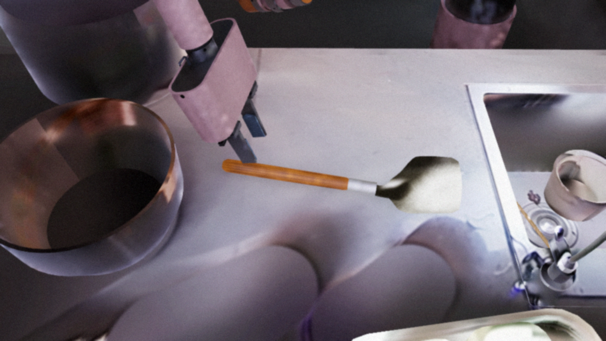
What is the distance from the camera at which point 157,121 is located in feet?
2.054

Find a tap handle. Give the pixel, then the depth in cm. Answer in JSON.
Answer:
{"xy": [557, 243], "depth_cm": 59.2}

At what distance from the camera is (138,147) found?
69.9cm

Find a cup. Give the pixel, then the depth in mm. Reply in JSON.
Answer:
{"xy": [564, 202], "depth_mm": 873}

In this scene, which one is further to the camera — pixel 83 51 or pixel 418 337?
pixel 83 51

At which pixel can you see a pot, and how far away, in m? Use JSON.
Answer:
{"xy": [106, 155], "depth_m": 0.707}

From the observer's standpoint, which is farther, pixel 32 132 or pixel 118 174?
pixel 118 174

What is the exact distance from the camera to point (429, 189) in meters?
0.656

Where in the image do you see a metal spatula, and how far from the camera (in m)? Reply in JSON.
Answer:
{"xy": [437, 175], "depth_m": 0.667}

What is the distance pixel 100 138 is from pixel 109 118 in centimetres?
4.3

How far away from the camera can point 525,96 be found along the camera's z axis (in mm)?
824

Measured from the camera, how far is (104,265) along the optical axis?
55.0cm

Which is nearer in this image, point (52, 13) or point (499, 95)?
point (52, 13)

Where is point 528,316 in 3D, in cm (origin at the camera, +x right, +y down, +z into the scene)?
(21.2, 13.7, 43.0)

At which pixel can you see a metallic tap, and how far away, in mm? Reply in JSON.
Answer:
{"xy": [557, 274], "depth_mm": 584}

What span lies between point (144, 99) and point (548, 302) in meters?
0.678

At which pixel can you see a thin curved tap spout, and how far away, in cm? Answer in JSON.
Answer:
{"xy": [584, 253], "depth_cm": 54.0}

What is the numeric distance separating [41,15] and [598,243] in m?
0.793

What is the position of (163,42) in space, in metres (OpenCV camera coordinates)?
(-0.224, -0.206, 0.735)

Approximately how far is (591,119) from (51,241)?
0.946 m

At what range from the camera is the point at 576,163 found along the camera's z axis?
0.918 meters

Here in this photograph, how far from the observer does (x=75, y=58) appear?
0.682 metres

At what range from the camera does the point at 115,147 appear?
703 mm
